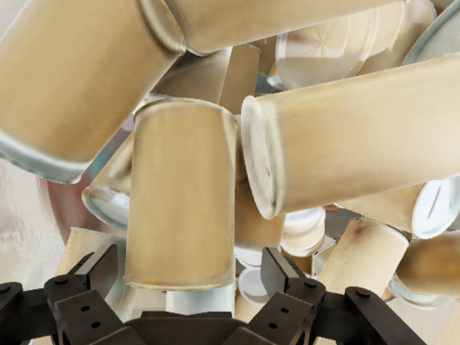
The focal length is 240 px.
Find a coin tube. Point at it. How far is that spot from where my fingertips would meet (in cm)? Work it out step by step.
Where the fingertips would meet: at (190, 256), depth ≈ 15.1 cm
Coin tube: at (196, 166), depth ≈ 12.5 cm
Forward = object depth - fingertip depth = 12.5 - 15.1 = -2.6 cm
Right of the fingertips ≈ 0.4 cm
Down from the fingertips ≈ -5.1 cm
Straight-line distance = sqrt(forward^2 + right^2 + down^2) = sqrt((-2.6)^2 + 0.4^2 + (-5.1)^2) = 5.7 cm
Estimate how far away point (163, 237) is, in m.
0.119
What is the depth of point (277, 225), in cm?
18.1
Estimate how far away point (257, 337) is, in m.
0.063
